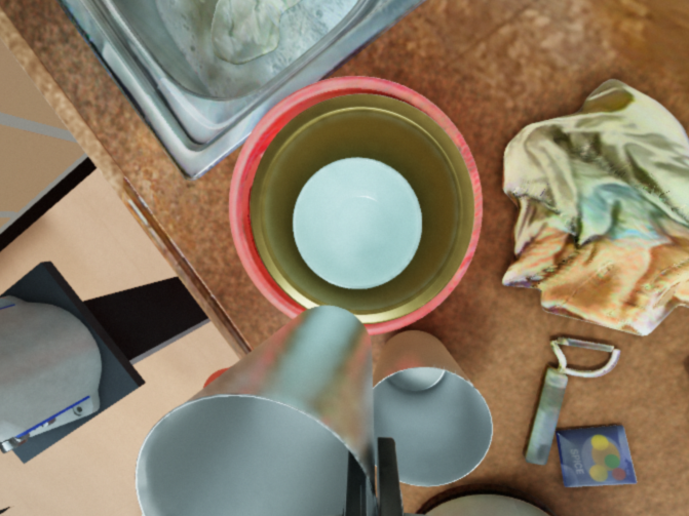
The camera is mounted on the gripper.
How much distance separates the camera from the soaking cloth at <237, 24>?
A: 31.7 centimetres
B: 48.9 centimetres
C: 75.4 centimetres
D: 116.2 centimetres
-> B: 48.9 centimetres
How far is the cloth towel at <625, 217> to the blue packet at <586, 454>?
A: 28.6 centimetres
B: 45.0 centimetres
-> A: 28.6 centimetres
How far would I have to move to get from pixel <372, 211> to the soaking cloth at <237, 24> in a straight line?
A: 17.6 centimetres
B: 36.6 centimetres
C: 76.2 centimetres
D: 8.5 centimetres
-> B: 36.6 centimetres
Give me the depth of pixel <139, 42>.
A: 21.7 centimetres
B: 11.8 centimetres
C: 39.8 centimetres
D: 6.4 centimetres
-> C: 39.8 centimetres
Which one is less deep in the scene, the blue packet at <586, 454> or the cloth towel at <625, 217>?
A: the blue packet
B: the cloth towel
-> B: the cloth towel
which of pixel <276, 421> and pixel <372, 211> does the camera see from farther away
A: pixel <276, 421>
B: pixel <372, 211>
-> B: pixel <372, 211>
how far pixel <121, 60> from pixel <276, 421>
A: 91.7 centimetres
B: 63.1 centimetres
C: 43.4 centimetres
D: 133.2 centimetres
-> C: 43.4 centimetres
